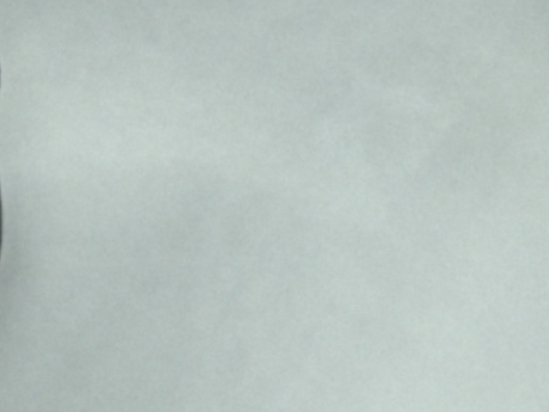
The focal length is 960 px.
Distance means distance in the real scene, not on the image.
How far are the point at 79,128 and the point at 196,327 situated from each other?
0.048 metres

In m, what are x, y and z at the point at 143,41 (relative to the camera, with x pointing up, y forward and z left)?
(0.036, 0.218, 0.029)

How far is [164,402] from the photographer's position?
0.170 meters

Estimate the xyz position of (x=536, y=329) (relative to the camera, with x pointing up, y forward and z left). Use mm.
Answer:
(-28, 215, -60)

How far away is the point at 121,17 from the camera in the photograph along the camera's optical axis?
22.0cm

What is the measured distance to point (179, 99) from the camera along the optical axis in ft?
0.697

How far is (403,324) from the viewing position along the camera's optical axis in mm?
201

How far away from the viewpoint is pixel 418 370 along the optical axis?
19.6 cm

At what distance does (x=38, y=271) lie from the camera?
0.577 ft

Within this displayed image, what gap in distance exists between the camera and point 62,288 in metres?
0.176

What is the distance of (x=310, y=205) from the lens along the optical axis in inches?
8.27

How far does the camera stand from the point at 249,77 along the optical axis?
8.85 inches

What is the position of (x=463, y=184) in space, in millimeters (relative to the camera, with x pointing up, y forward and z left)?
(5, 233, -46)
